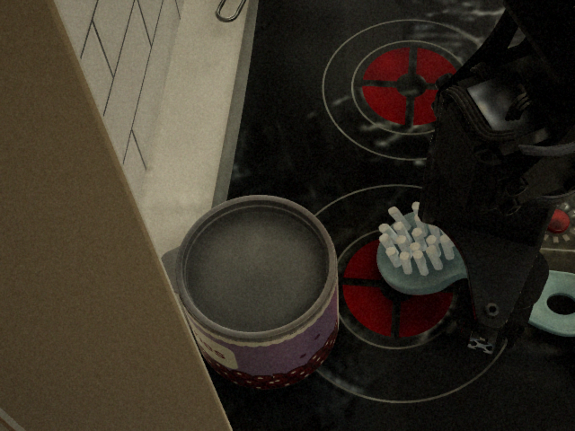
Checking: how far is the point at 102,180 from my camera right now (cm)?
15.3 cm
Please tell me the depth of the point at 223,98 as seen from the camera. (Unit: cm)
46.9 cm
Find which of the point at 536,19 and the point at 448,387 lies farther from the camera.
the point at 448,387
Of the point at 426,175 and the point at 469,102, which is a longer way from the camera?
the point at 426,175
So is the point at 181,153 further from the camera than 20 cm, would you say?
yes
